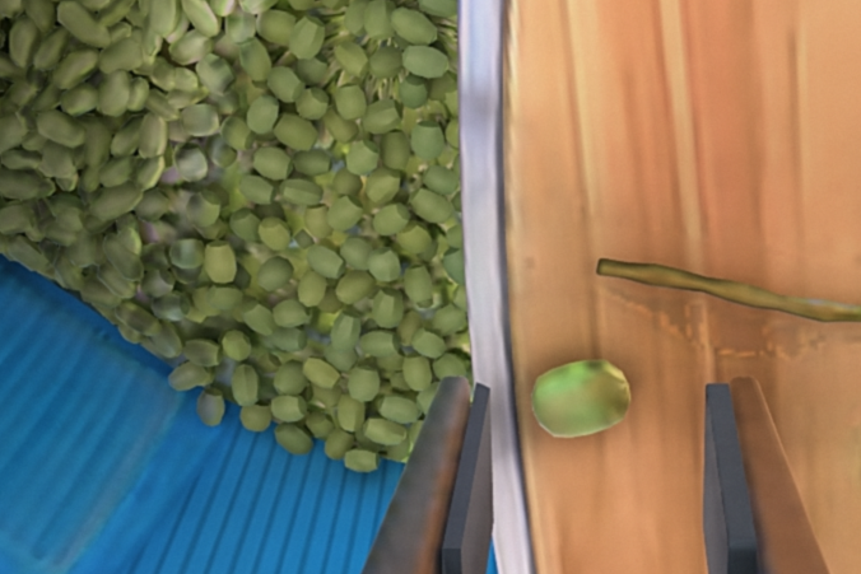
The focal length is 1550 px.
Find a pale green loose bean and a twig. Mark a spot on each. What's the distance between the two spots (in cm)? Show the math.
Pale green loose bean: at (600, 388), depth ≈ 21.1 cm
Twig: at (611, 269), depth ≈ 20.9 cm
Difference across the image ≈ 1.6 cm
Depth difference = 21.1 - 20.9 = 0.2 cm
Distance = sqrt(difference across the image^2 + depth difference^2) = sqrt(1.6^2 + 0.2^2) = 1.6 cm
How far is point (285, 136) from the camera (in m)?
0.502
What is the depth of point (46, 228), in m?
0.512
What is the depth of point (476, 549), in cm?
18.5
